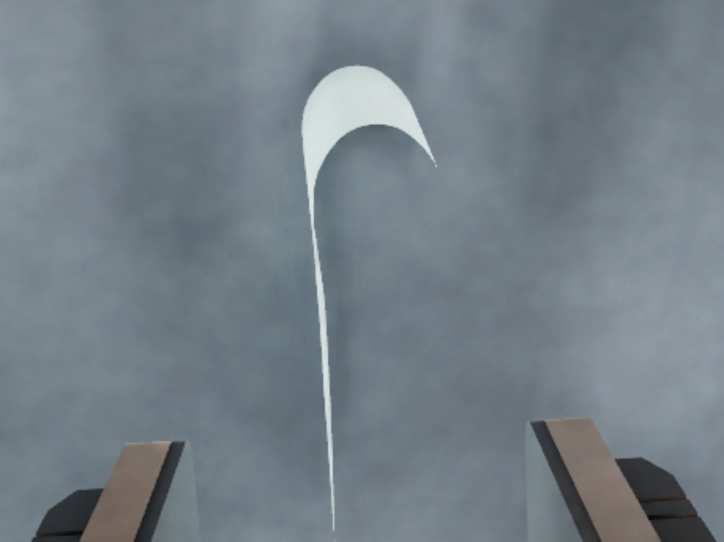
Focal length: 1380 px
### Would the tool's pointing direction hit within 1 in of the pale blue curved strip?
no

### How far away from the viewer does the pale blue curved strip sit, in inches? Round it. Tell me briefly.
The range from the camera to the pale blue curved strip is 6 in.

